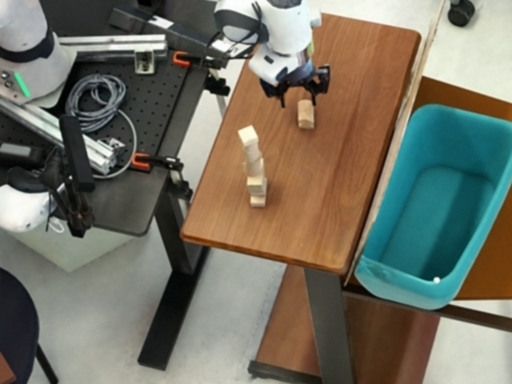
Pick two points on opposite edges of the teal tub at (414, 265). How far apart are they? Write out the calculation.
Physical span ≈ 41.9 cm
Edges: (405, 304), (474, 113)
Span in pixels = √((474 − 405)² + (304 − 113)²) = 203 px
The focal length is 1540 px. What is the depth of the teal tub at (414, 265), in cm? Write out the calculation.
Distance = focal length × physical span / span in pixels = 1540 × 41.9 / 203 = 317.9 cm
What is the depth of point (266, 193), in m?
3.11
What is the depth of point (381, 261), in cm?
317.2
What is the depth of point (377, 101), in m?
3.20
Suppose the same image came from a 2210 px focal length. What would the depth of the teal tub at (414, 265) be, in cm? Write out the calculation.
Distance = focal length × physical span / span in pixels = 2210 × 41.9 / 203 = 456.2 cm
